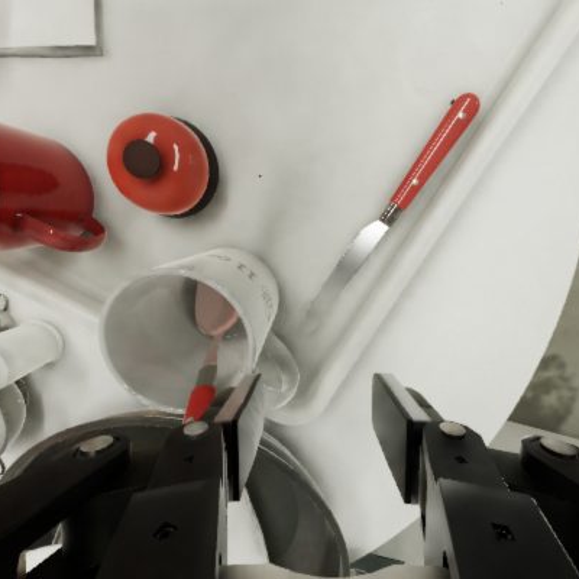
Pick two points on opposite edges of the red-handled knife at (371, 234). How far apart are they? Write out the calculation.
Physical size: about 20.7 cm
Edge pixels: (302, 330), (474, 95)
Size in the image = sqrt((474 - 302)^2 + (330 - 95)^2) = 291 px
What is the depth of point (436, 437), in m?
0.062
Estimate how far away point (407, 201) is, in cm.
20.9
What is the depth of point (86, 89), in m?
0.205
